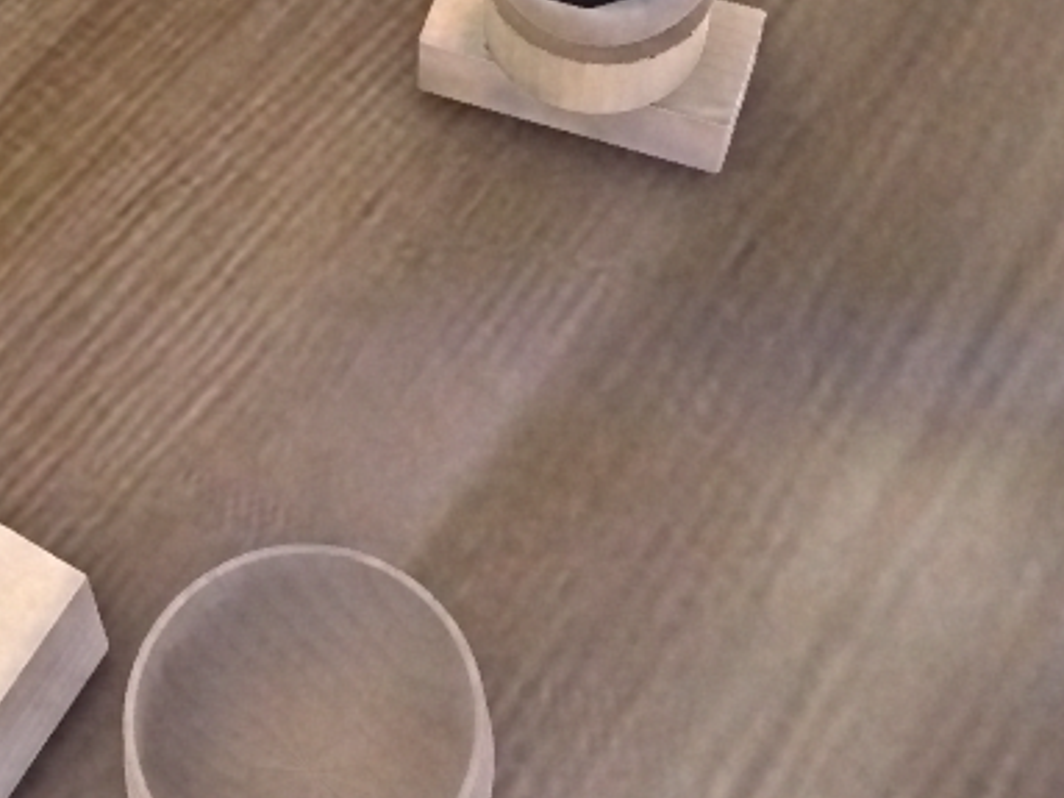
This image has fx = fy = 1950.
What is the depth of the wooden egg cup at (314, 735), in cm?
25.0
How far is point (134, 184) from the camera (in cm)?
37.4
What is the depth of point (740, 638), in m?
0.31
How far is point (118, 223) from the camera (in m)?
0.37
